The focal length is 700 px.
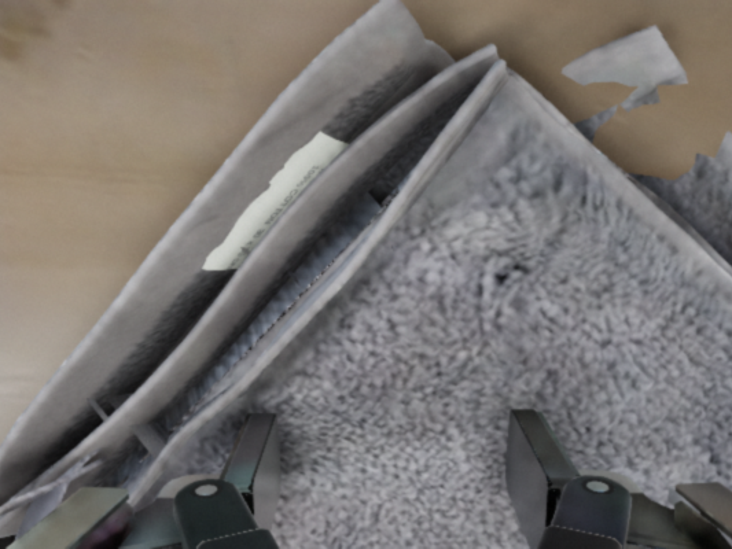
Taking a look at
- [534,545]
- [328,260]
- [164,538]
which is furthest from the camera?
[328,260]

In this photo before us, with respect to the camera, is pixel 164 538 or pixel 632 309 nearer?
pixel 164 538

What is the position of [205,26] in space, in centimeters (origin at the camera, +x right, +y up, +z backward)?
(-3.9, 6.0, -16.8)

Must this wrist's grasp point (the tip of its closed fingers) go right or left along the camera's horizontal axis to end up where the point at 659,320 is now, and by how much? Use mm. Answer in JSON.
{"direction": "right", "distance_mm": 63}

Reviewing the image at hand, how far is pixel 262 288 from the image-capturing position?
167 mm

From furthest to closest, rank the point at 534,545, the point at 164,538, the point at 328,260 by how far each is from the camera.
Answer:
the point at 328,260, the point at 534,545, the point at 164,538

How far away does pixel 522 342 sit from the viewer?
0.543 ft

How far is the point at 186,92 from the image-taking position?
0.171 meters

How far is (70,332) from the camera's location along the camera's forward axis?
182mm

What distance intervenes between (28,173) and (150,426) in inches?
2.76

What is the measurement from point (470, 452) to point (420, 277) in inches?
1.85

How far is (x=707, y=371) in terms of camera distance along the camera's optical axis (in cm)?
16.8

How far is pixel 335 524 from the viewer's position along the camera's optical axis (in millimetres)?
179

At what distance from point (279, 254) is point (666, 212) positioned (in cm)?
9.4

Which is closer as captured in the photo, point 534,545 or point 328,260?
point 534,545

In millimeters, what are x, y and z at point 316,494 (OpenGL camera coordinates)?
(-13, -57, -180)

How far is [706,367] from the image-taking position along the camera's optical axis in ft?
0.549

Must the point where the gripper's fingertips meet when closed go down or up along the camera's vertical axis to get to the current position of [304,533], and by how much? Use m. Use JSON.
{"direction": "down", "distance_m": 0.024}

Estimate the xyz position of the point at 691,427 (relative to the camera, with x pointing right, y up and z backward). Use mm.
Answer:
(79, -37, -170)

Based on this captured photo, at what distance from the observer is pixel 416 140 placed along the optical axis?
0.549ft

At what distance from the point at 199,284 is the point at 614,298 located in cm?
9.8

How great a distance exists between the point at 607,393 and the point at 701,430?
0.026 metres

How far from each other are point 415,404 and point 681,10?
0.113 metres

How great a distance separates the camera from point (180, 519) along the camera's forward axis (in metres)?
0.120

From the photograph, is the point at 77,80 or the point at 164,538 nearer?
the point at 164,538

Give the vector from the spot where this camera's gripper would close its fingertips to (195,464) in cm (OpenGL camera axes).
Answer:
(-5.1, -0.6, -0.2)

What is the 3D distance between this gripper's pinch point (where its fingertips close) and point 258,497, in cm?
4.5
